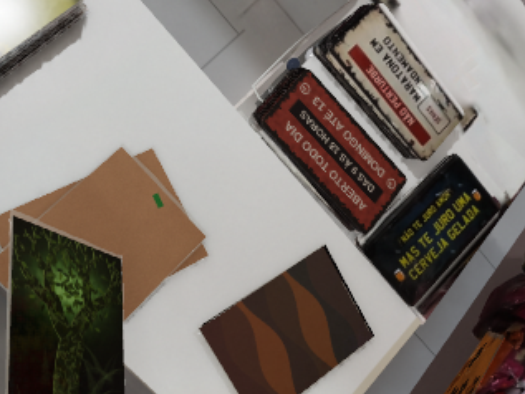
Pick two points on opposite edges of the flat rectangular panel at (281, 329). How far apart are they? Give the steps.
Real size ~ 20.7 cm
Opposite edges: (255, 291), (317, 382)
Size in pixels = sqrt((317 - 255)**2 + (382 - 291)**2) = 110 px
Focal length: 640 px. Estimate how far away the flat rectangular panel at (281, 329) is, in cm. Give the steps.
Depth = focal length * real size / size in pixels = 640 * 20.7 / 110 = 120.4 cm
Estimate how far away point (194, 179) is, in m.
1.099
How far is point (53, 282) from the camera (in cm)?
80.4
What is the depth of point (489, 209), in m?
1.376
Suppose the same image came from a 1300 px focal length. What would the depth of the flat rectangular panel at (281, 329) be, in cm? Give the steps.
Depth = focal length * real size / size in pixels = 1300 * 20.7 / 110 = 244.6 cm
